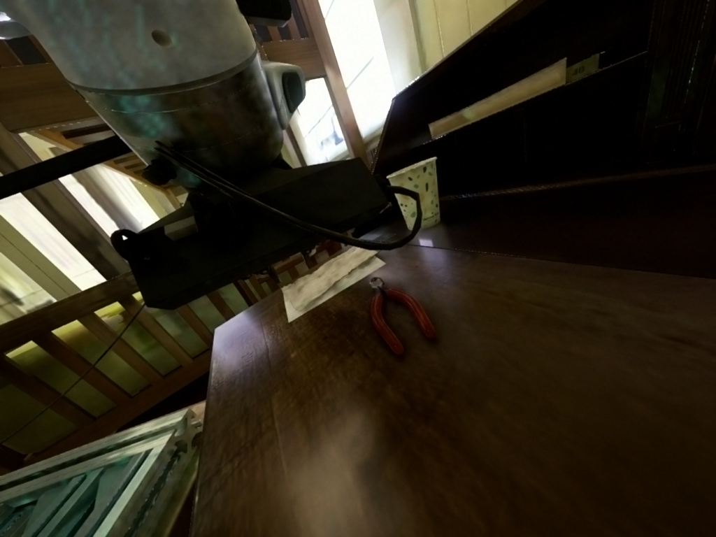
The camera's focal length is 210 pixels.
the red handled pliers at pixel (x=396, y=345) depth from viewpoint = 0.171 meters
estimated depth of the white folded cloth at pixel (x=333, y=277) = 0.336 meters
larger camera distance pixel (x=506, y=364) or pixel (x=492, y=326) = pixel (x=492, y=326)
pixel (x=564, y=166) z-depth = 0.396 meters
pixel (x=656, y=453) vs pixel (x=277, y=520) nearer camera = pixel (x=656, y=453)
